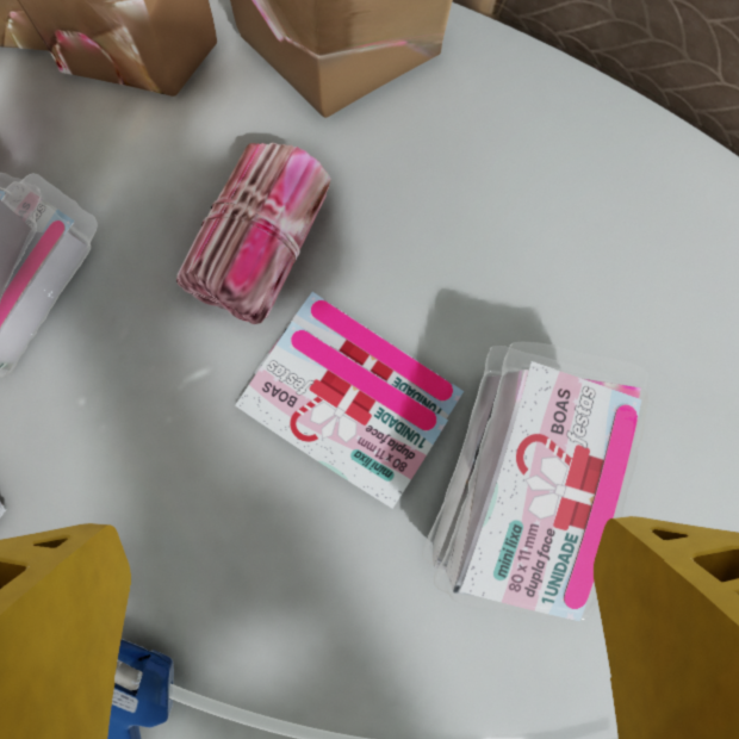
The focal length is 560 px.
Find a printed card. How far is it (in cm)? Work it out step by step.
Location: (387, 455)
Edge pixels: (263, 364), (420, 464)
Size in pixels = √((420 − 263)² + (464 − 364)²) = 186 px
Real size ≈ 8.9 cm
Distance = focal length × real size ÷ size in pixels = 560 × 8.9 ÷ 186 = 26.8 cm
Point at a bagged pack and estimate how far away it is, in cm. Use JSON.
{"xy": [528, 528], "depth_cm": 18.3}
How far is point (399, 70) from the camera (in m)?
0.302
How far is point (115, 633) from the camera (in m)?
0.081
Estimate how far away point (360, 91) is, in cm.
29.6
